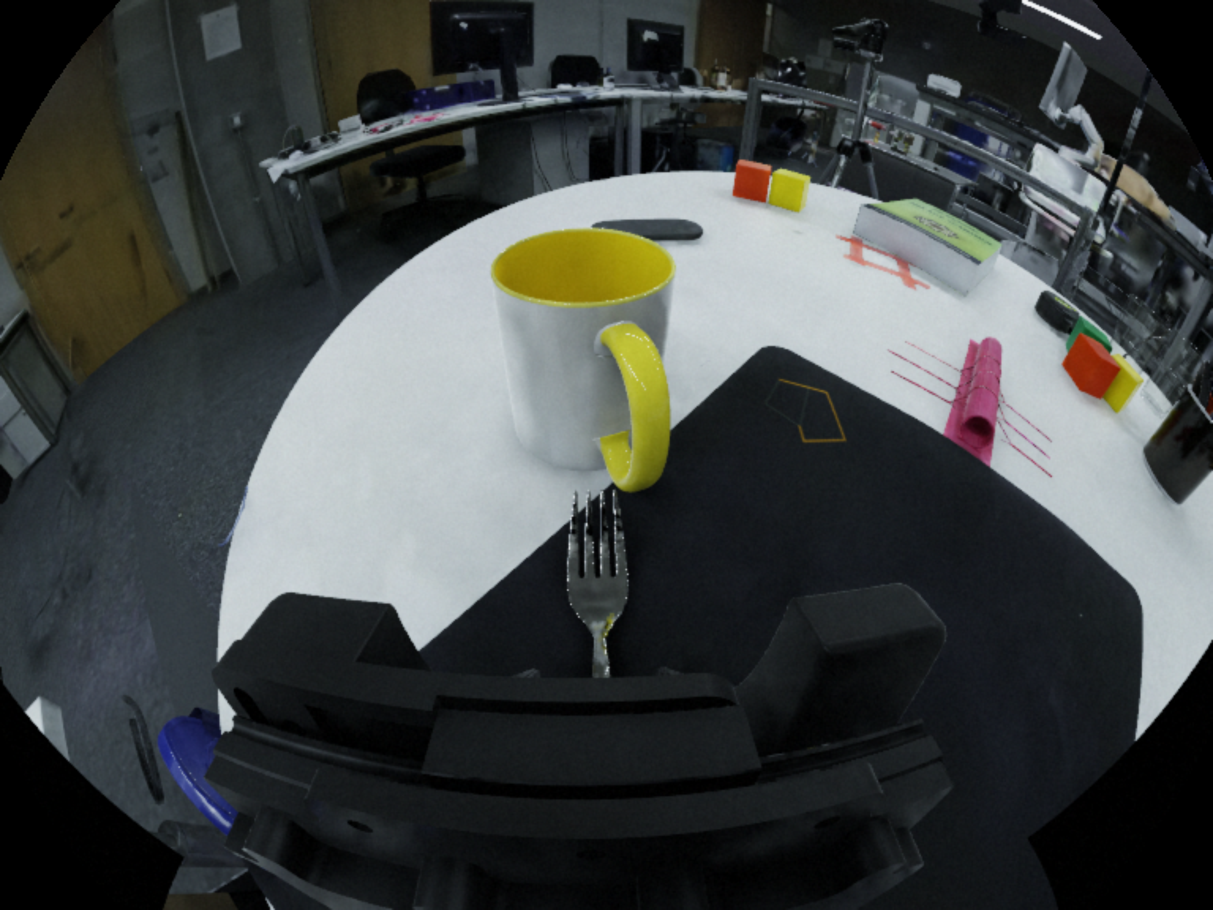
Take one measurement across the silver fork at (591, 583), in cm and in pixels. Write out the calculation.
Physical size ~ 2.5 cm
Edge pixels: (567, 583), (628, 583)
Size in the image = 628 - 567 = 61 px
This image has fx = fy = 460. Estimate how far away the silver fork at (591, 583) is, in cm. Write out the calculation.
Distance from the camera = focal length * physical size / size in the image = 460 * 2.5 / 61 = 18.9 cm
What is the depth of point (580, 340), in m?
0.17
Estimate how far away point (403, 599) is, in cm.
18.4
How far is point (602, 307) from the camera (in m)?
0.16
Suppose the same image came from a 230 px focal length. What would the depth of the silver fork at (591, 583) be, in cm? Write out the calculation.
Distance from the camera = focal length * physical size / size in the image = 230 * 2.5 / 61 = 9.4 cm
